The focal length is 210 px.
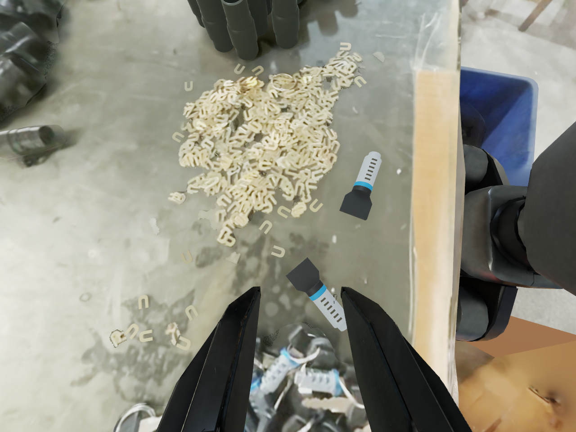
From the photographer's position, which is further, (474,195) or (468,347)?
(468,347)

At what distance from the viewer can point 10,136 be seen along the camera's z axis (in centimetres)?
19.7

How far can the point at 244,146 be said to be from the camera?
7.62 inches

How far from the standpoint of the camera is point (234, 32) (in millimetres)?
192

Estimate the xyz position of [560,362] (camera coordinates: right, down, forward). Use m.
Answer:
(0.832, 0.447, 0.645)

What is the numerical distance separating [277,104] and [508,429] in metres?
1.077

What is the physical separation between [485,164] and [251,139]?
0.374 metres

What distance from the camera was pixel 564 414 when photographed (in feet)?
2.040

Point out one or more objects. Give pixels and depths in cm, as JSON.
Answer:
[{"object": "grey blue slotted cylinder", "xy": [355, 204], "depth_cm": 17.6}]

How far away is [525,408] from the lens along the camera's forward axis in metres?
0.631

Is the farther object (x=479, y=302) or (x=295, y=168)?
(x=479, y=302)

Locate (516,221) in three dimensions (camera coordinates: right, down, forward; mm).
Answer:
(265, 7, 245)

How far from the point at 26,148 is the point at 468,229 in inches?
20.47

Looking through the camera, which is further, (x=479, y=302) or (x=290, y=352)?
(x=479, y=302)

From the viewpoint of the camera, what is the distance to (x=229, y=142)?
0.195 m

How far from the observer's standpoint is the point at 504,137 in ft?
2.486

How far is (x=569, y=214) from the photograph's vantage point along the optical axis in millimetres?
164

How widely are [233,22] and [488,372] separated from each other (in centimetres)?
104.8
